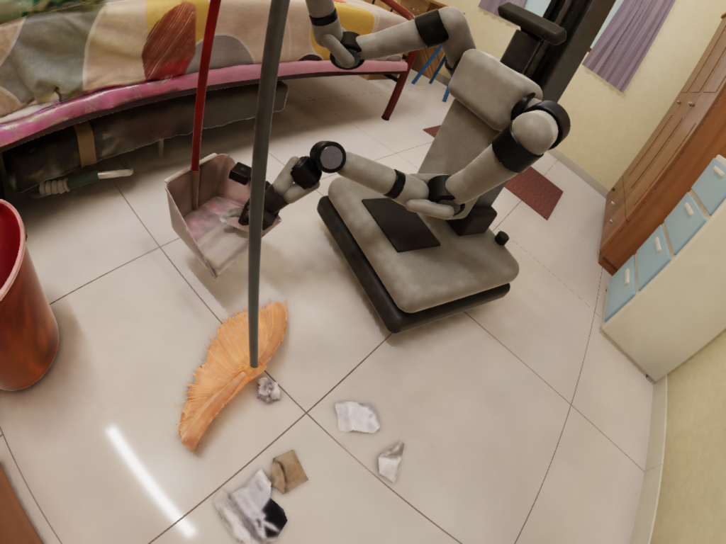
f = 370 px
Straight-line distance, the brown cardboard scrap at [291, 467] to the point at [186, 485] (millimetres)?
218
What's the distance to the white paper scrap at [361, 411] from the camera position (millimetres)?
796
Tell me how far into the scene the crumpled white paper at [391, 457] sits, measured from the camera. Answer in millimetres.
728
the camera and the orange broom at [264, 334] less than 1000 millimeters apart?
yes
